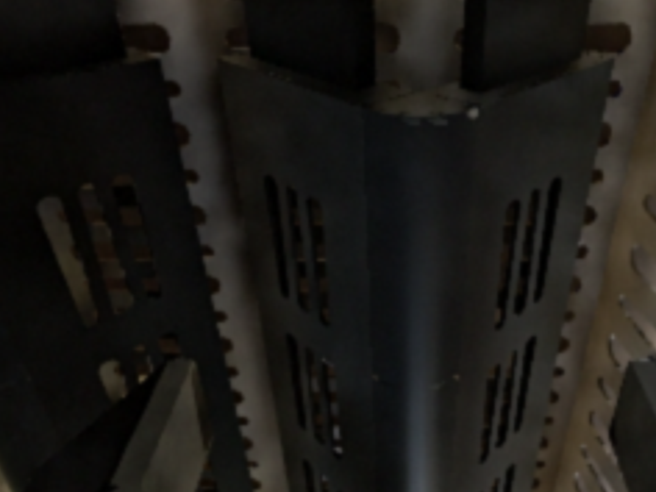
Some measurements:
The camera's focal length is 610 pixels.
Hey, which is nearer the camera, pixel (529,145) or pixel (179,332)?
pixel (529,145)
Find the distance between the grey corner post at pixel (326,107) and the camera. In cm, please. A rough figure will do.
12
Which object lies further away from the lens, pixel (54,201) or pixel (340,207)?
pixel (54,201)
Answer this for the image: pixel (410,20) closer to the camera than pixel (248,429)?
yes
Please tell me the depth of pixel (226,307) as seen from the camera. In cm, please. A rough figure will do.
20
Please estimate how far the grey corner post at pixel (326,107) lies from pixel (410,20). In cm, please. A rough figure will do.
4
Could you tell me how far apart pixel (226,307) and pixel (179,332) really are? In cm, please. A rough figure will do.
2
